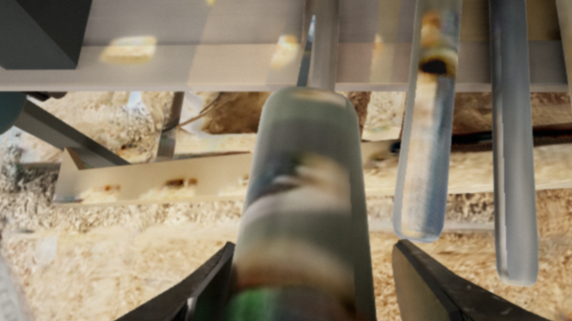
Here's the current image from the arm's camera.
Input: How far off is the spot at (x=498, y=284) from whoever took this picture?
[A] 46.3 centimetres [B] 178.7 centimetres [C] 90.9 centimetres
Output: C
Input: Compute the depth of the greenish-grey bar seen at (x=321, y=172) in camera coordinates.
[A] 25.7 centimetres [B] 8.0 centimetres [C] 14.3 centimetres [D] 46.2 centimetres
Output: C
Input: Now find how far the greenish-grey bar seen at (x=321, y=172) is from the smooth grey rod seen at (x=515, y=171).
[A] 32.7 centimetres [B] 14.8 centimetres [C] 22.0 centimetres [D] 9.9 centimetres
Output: C
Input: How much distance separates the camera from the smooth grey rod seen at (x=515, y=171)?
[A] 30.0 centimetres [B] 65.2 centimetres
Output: A
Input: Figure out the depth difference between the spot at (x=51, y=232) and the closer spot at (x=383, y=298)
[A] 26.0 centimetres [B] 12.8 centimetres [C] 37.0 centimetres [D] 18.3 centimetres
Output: A
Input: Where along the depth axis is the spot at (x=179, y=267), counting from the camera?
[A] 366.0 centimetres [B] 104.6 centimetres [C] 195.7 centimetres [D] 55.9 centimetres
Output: B
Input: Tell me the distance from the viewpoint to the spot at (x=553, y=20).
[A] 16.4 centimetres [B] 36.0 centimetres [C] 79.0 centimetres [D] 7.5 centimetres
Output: B
